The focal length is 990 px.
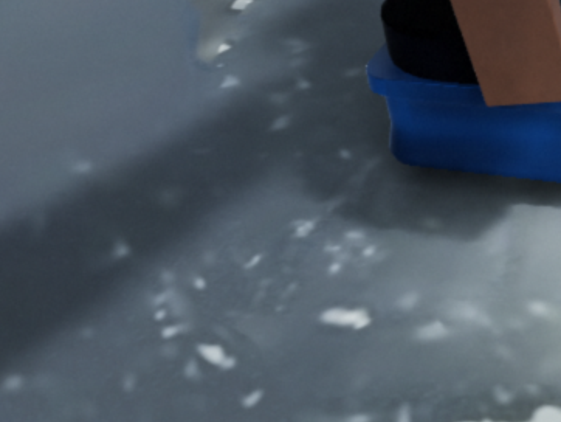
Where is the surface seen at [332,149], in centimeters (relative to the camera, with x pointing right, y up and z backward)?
(1.8, 2.1, -34.9)

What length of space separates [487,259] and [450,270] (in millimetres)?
11

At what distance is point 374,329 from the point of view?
0.272m

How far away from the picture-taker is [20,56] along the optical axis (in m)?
0.467

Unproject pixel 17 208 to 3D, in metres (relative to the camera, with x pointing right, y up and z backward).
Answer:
(-0.093, 0.001, -0.362)

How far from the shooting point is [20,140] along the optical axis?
40.2cm

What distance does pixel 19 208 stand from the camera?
36.2cm

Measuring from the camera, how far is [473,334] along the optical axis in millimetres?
262

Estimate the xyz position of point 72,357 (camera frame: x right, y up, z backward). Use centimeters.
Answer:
(-5.9, -4.2, -29.0)

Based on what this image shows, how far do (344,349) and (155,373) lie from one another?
0.053 m

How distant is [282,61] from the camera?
0.411 m

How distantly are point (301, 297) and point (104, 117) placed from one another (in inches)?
5.92

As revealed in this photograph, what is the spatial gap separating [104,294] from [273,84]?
0.125 metres

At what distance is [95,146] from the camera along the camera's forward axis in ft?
1.267

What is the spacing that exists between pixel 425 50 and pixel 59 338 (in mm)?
137

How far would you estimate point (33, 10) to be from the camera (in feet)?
1.672

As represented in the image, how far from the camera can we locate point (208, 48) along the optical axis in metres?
0.434
